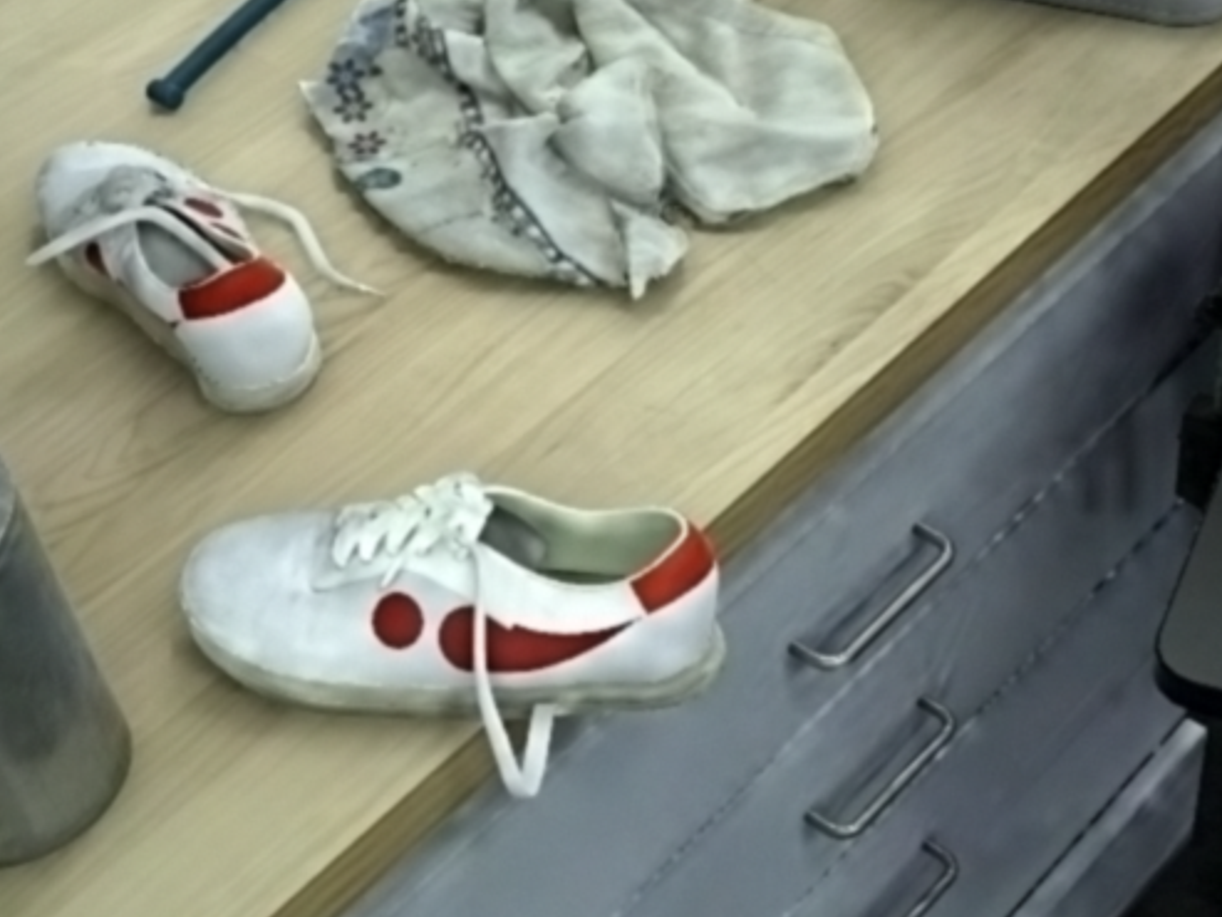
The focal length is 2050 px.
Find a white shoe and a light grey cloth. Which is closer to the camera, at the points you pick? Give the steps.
White shoe: at (397, 638), depth ≈ 84.3 cm
Light grey cloth: at (670, 115), depth ≈ 109.8 cm
Comparison: 84.3 < 109.8
Answer: white shoe
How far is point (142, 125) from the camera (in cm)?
119.1
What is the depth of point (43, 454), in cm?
100.5
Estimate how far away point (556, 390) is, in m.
0.99
